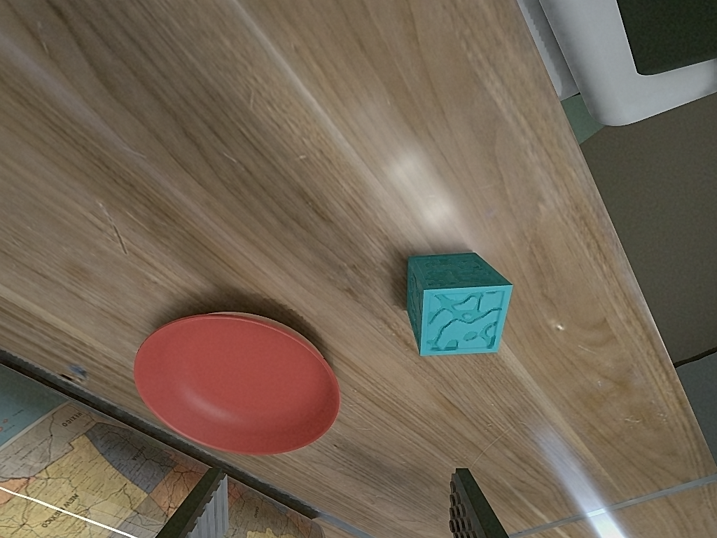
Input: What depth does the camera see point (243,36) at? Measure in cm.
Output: roughly 13.1 cm
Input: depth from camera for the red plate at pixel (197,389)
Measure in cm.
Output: roughly 24.1 cm
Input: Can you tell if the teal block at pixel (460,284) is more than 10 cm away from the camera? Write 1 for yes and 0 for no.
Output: 1
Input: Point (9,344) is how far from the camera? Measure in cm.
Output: roughly 22.5 cm
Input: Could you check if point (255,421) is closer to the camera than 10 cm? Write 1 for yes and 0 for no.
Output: 0
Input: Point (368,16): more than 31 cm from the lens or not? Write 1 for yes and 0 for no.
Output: 0
